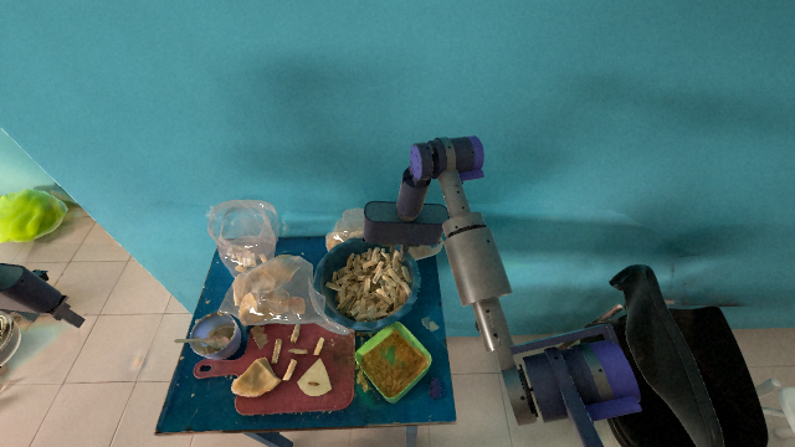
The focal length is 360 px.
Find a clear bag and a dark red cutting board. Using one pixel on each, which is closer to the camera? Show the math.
Clear bag: at (250, 225), depth ~ 94.8 cm
Dark red cutting board: at (286, 400), depth ~ 75.2 cm
Compare the depths: 75.2 < 94.8
Answer: dark red cutting board
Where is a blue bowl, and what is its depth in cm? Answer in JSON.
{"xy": [340, 256], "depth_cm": 89.8}
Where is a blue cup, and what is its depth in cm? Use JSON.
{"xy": [227, 350], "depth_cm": 77.6}
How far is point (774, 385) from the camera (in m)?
1.075
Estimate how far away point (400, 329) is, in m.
0.808
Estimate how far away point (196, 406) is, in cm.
75.4
